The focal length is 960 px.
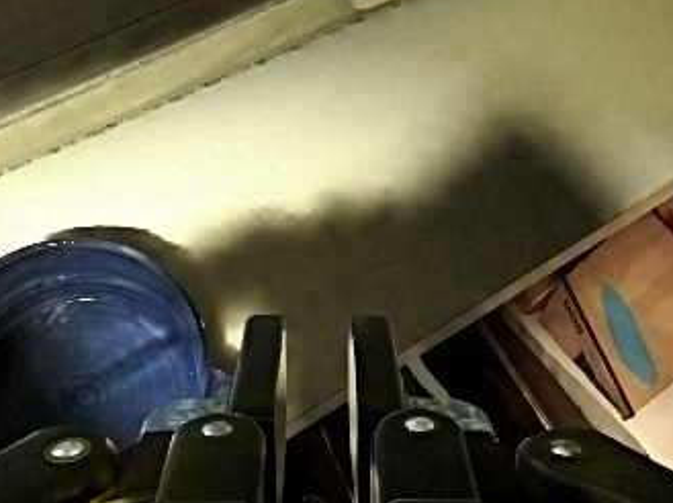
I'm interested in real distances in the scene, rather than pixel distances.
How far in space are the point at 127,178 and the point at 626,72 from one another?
10.44 inches

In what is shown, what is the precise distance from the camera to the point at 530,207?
0.472m

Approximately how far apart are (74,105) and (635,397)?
1.211 feet

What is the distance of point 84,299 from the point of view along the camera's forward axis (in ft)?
1.392

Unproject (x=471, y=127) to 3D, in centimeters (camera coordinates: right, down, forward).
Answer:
(6.8, -6.2, 48.8)

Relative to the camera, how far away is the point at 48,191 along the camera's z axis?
0.451 m

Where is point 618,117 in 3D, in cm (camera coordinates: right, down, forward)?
(14.5, -6.9, 49.9)

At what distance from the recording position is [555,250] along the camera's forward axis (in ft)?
1.520

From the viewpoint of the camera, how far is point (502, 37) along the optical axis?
0.514 metres

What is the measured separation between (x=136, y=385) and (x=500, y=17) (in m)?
0.275

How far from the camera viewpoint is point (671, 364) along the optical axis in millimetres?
579

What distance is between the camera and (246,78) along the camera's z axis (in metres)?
0.488

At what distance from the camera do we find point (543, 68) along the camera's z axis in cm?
50.8

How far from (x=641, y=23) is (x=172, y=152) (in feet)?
0.860
